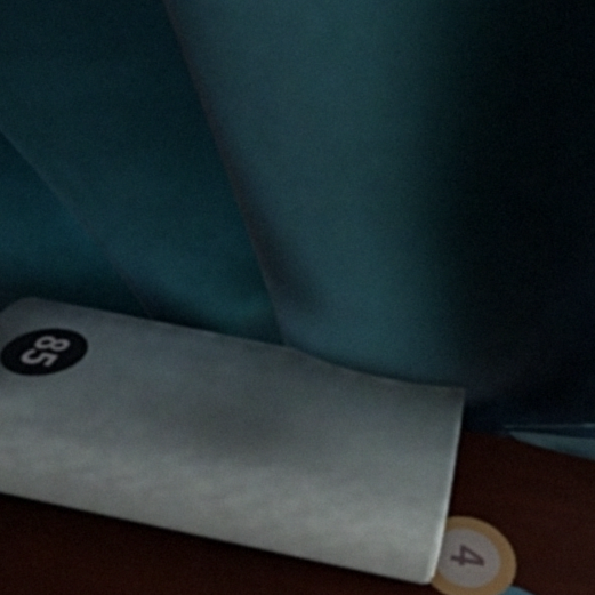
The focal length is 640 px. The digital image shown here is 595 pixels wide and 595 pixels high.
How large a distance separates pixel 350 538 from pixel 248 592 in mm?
31

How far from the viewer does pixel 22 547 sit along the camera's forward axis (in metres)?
0.175

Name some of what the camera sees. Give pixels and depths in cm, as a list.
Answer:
- white power bank (82, 409): 18.5 cm

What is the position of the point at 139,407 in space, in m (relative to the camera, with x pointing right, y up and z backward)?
(-0.043, -0.032, -0.185)

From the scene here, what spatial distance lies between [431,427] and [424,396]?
1.4 cm

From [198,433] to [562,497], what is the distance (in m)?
0.112

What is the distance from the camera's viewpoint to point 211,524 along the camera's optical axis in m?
0.165

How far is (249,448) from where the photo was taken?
0.563 ft

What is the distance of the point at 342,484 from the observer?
16.1 centimetres

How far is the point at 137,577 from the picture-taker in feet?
0.546

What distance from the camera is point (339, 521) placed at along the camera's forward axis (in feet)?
0.505

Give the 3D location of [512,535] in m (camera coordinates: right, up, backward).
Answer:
(0.062, -0.070, -0.174)

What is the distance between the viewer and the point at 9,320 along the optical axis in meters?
0.220

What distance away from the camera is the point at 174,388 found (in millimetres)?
192

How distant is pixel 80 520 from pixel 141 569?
2.5 centimetres

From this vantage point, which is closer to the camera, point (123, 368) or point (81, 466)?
point (81, 466)

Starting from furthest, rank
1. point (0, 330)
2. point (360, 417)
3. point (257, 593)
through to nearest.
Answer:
point (0, 330), point (360, 417), point (257, 593)

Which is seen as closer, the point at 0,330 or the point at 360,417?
the point at 360,417
